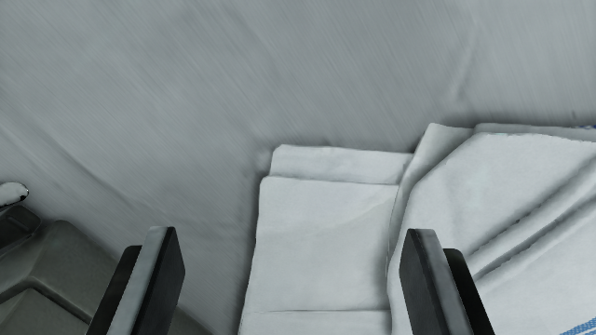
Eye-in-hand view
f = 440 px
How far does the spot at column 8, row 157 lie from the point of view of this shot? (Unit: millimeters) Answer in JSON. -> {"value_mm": 241}
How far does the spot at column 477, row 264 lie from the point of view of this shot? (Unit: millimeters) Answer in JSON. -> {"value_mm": 253}
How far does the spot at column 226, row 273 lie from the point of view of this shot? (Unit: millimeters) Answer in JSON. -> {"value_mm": 296}
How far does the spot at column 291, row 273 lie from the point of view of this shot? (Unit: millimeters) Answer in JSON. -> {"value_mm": 287}
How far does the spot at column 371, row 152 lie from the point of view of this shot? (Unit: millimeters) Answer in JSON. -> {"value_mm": 238}
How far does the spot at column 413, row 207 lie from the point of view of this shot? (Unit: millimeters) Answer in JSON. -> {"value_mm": 244}
